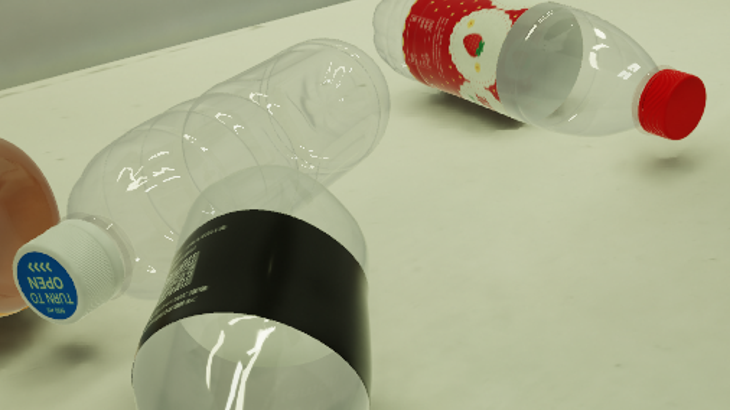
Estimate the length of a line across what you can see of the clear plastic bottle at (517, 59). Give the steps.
True size ~ 6.2 cm
Edges: (499, 112), (538, 0)
Size in the image = sqrt((538 - 499)**2 + (112 - 0)**2) = 119 px
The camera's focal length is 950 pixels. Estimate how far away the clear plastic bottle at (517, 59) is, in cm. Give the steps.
Depth = focal length * true size / size in the image = 950 * 6.2 / 119 = 49.5 cm
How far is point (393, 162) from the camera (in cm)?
49.1
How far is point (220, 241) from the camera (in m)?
0.250
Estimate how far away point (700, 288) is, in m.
0.353
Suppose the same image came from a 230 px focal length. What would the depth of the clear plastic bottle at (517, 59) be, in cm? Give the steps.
Depth = focal length * true size / size in the image = 230 * 6.2 / 119 = 12.0 cm
